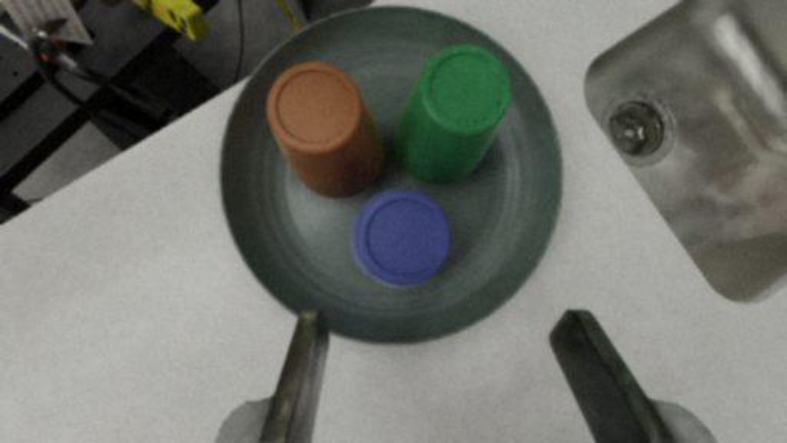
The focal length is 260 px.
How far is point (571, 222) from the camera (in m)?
0.231
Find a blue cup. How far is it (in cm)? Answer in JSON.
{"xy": [417, 237], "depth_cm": 14.1}
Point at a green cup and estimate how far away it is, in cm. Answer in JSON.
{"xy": [468, 116], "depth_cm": 14.5}
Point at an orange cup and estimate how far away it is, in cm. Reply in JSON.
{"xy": [329, 108], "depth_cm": 14.3}
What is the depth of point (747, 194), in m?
0.379
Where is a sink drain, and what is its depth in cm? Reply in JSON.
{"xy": [635, 129], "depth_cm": 42.3}
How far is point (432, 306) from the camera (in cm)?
20.8
